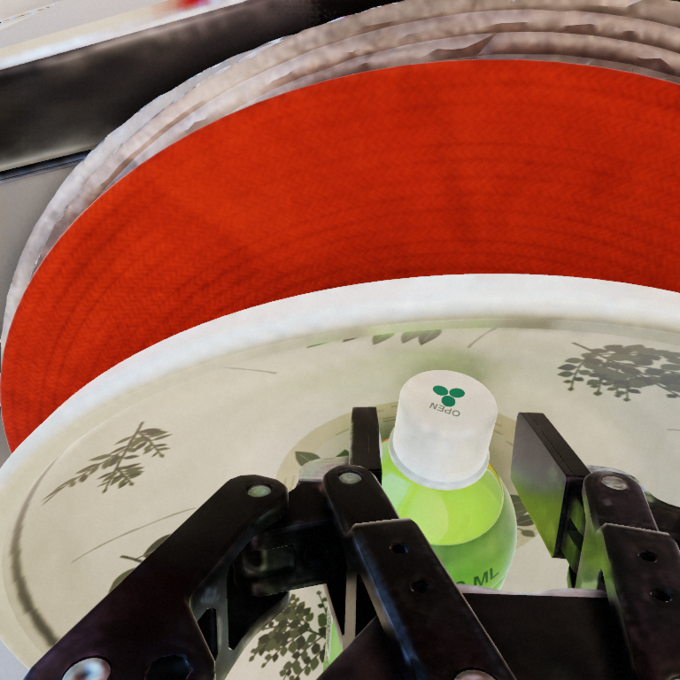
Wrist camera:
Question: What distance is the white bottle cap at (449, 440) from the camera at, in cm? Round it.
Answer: About 17 cm.

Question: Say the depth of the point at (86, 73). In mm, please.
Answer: Roughly 175 mm from the viewpoint.

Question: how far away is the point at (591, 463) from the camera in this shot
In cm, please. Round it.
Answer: Around 24 cm.

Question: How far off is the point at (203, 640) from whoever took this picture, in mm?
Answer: The depth is 81 mm.

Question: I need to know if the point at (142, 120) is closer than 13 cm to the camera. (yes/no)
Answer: No.

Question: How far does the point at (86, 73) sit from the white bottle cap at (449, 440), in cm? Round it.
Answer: The distance is about 15 cm.

